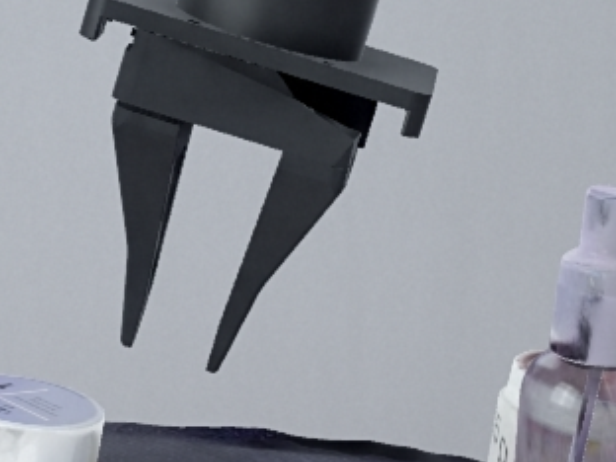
How far are the point at (356, 4) and the point at (26, 387) from each other? Report lengths in m.
Answer:
0.15 meters
Find the depth of the point at (275, 453). Report lengths in m.
Answer:
1.35 meters
what depth is the point at (299, 10) at
Report lengths in m.
Answer:
1.16 meters
How much distance lies between the point at (271, 449) and the point at (26, 421), point to point? Report lengths in m.
Answer:
0.19 meters
What's the spatial distance between the point at (299, 10) and the point at (275, 453)? Report lengths in m.
Answer:
0.23 meters
